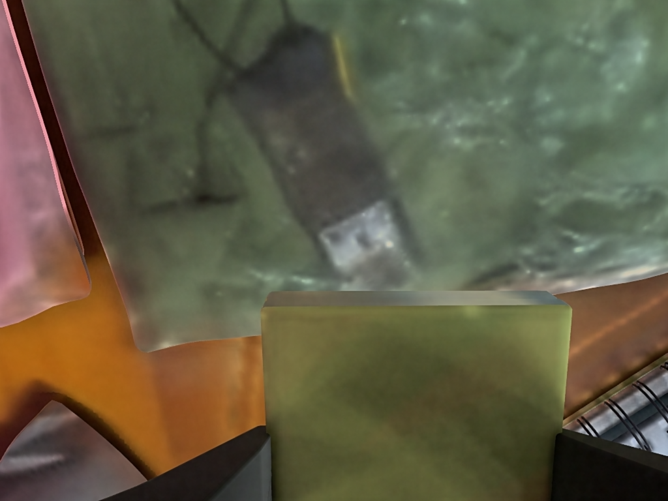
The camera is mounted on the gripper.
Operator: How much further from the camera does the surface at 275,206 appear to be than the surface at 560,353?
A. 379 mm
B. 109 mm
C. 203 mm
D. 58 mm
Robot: B
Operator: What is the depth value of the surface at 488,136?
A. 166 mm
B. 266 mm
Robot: A
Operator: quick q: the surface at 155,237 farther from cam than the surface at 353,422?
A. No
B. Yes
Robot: B
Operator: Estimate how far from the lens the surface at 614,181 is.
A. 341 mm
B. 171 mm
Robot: B
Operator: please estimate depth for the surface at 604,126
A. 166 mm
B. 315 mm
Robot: A
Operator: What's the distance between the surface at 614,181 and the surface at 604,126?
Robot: 19 mm
